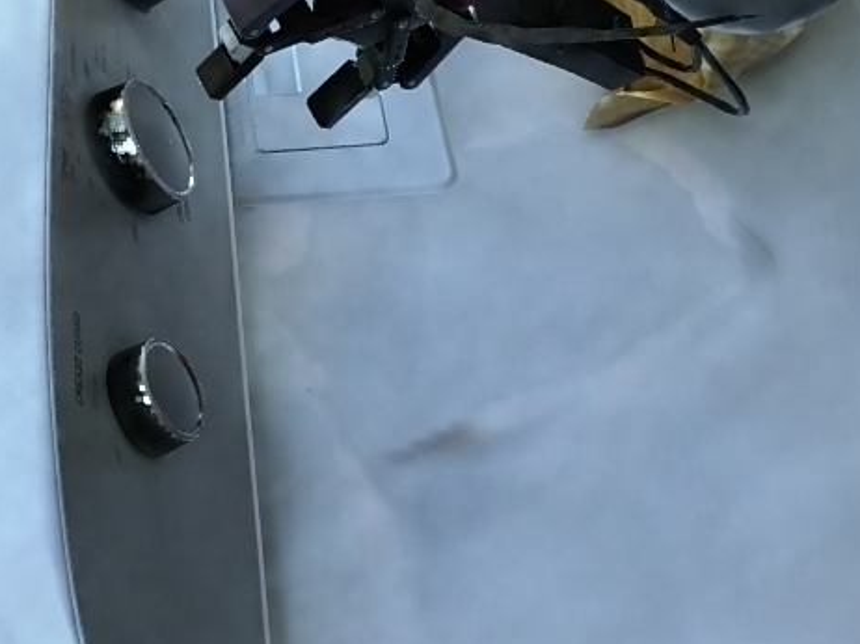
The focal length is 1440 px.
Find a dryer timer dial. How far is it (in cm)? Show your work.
Position in the image: (159, 177)
Edges: (113, 87), (172, 206)
Size in pixels = sqrt((172 - 113)^2 + (206 - 87)^2) = 133 px
True size ≈ 6.8 cm
Depth = focal length * true size / size in pixels = 1440 * 6.8 / 133 = 73.6 cm
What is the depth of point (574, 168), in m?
0.927
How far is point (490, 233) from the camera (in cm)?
88.5
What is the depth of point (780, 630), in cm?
72.9
